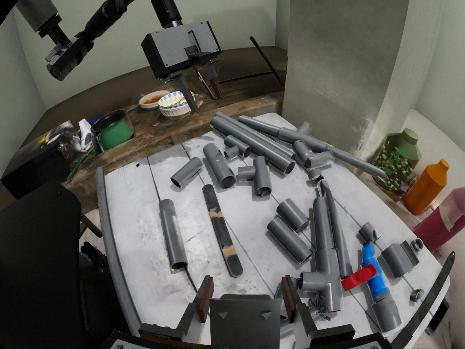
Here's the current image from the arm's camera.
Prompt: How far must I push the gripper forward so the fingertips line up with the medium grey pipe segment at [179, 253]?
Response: Something like 9.3 centimetres.

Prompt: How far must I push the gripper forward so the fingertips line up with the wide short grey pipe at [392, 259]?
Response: Something like 7.3 centimetres.

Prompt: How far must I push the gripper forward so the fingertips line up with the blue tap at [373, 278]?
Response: Something like 5.6 centimetres.

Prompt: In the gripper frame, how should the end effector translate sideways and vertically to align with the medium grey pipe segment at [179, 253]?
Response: Move the gripper 9.5 centimetres left and 1.8 centimetres down.

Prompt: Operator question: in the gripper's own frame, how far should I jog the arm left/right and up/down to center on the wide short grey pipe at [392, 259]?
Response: The in-plane displacement from the gripper axis to the wide short grey pipe at [392, 259] amounts to 21.9 centimetres right and 3.3 centimetres down.

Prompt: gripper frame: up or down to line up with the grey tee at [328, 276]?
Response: In the tool frame, pointing straight at the grey tee at [328, 276] requires the gripper to move down.

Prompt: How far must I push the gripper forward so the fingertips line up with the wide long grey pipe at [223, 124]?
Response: Something like 31.4 centimetres.

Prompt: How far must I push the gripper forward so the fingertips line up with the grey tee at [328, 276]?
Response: Something like 6.2 centimetres.

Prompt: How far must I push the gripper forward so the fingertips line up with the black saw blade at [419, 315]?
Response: Something like 1.4 centimetres.

